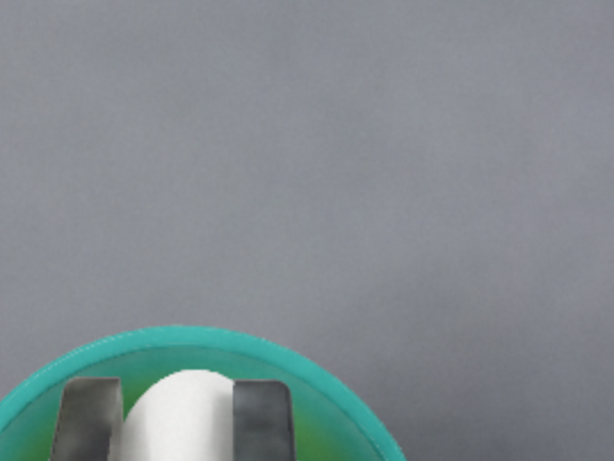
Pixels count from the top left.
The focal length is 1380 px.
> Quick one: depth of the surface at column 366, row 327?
about 26.3 centimeters
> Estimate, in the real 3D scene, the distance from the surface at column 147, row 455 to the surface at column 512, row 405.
about 12.8 centimeters
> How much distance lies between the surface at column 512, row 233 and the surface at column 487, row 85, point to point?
about 3.1 centimeters
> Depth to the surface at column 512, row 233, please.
about 27.0 centimeters
